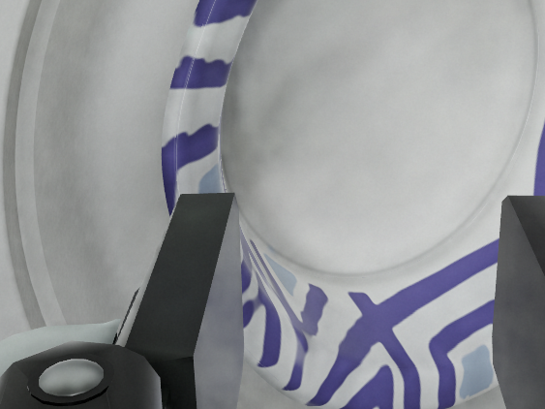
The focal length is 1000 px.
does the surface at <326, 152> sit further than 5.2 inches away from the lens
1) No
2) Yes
2)
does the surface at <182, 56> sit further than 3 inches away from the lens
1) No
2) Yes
2)
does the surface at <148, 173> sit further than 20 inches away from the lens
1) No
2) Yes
1)
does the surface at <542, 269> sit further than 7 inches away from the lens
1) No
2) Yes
1)
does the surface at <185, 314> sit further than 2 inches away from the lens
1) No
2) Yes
2)
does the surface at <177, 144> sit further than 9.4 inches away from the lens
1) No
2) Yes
1)
